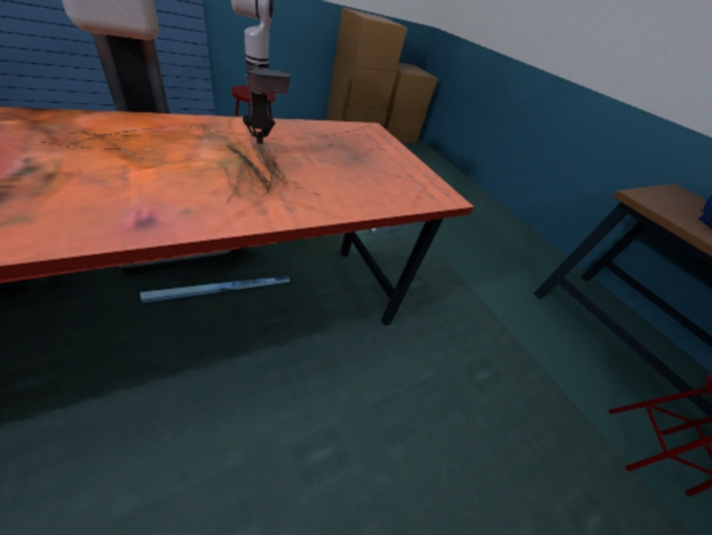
> Is the blue-grey bar at [198, 290] less than 600 millimeters out from the lens? Reply YES or NO.
NO.
> The point at [159, 379]: more than 600 millimeters from the lens or not? Reply YES or NO.
YES.
> Between the point at [95, 388] and the point at [440, 375], which is further from where the shot was taken?
The point at [440, 375].
